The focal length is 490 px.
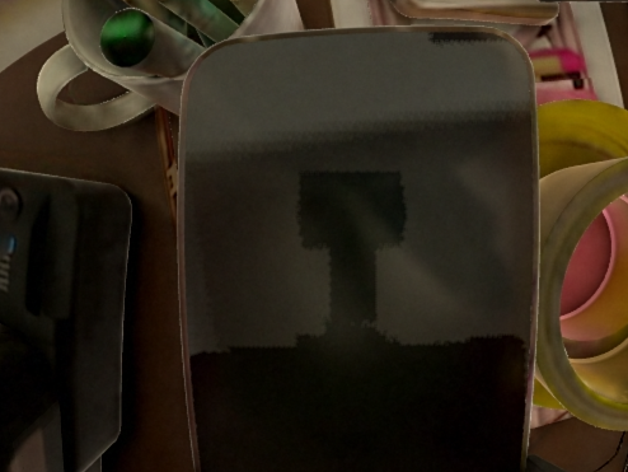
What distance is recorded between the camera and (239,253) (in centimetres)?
9.6

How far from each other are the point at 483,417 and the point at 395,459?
2.1 centimetres

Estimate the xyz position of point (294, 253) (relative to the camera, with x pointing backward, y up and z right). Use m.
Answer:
(-0.096, -0.003, -0.004)

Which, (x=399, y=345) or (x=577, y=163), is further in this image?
(x=577, y=163)

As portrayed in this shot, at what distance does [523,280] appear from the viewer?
0.093 meters

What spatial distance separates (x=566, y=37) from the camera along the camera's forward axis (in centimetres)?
22.0

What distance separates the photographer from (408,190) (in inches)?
3.68

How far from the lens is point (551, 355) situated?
0.131 meters

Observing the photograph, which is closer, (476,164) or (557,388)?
(476,164)

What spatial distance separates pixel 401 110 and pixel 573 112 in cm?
12.5

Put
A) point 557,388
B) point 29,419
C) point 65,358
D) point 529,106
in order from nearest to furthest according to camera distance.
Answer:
point 529,106 → point 557,388 → point 29,419 → point 65,358

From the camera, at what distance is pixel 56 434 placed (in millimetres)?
184

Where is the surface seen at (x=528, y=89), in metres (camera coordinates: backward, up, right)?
(-0.091, 0.031, 0.044)

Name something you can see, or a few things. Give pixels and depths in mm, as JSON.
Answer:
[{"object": "black smartphone", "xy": [309, 277], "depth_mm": 96}]

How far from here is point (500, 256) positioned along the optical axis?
3.66 inches

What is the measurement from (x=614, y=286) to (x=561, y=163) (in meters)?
0.080

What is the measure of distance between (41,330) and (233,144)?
14.8 centimetres

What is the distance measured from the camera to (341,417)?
0.097 meters
